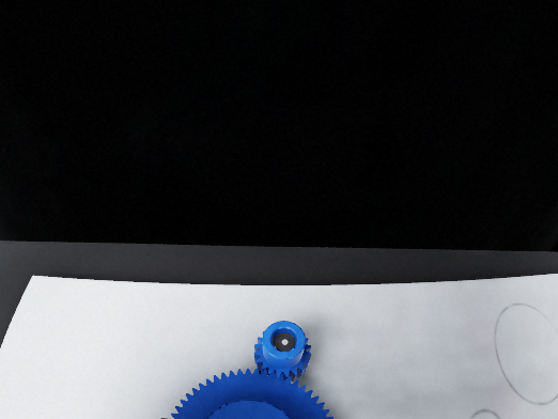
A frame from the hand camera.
Prompt: Guess how far the small blue gear at pixel column 268, row 359 is from the lens. Measure in cm. Round it.
Response: 9 cm

Prompt: What distance is the point at column 510, row 274 from the camera at, in cm? Round it.
Response: 15 cm

Prompt: is the point at column 249, row 278 nearer to camera compared to the point at column 380, row 403
Response: No

Prompt: Estimate the real-world distance between the point at column 262, row 406 and the small blue gear at pixel column 268, row 359. Measure in cm. Round it.
Response: 2 cm

Prompt: Camera distance of the point at column 496, row 366, in cm? Round it.
Response: 10 cm

